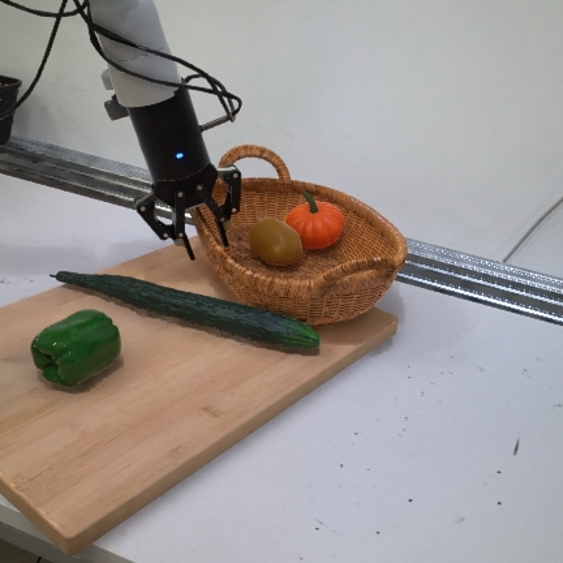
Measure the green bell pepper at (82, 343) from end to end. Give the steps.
Real span ≈ 8.8 cm
Edges: (39, 368), (116, 325)
Apparent span = sqrt((116 - 39)^2 + (368 - 325)^2) = 88 px
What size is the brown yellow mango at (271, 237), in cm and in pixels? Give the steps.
Real span ≈ 8.2 cm
Edges: (256, 222), (295, 261)
Apparent span = sqrt((295 - 256)^2 + (261 - 222)^2) = 55 px
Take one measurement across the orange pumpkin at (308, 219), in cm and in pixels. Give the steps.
Real span ≈ 8.0 cm
Edges: (292, 209), (337, 238)
Apparent span = sqrt((337 - 292)^2 + (238 - 209)^2) = 54 px
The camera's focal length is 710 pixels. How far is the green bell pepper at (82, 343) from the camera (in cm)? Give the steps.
Depth = focal length * real span / apparent span = 710 * 8.8 / 88 = 71.0 cm
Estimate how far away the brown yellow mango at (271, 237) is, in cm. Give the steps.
Depth = focal length * real span / apparent span = 710 * 8.2 / 55 = 105.9 cm
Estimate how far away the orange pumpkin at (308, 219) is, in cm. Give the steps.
Depth = focal length * real span / apparent span = 710 * 8.0 / 54 = 105.2 cm
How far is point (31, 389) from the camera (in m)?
0.735
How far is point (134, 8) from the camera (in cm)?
73.6
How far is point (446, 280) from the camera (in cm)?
119.7
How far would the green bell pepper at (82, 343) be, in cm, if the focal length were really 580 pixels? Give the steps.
Depth = focal length * real span / apparent span = 580 * 8.8 / 88 = 58.0 cm
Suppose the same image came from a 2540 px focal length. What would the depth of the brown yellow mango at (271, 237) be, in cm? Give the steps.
Depth = focal length * real span / apparent span = 2540 * 8.2 / 55 = 378.7 cm
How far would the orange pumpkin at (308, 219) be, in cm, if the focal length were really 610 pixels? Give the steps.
Depth = focal length * real span / apparent span = 610 * 8.0 / 54 = 90.4 cm
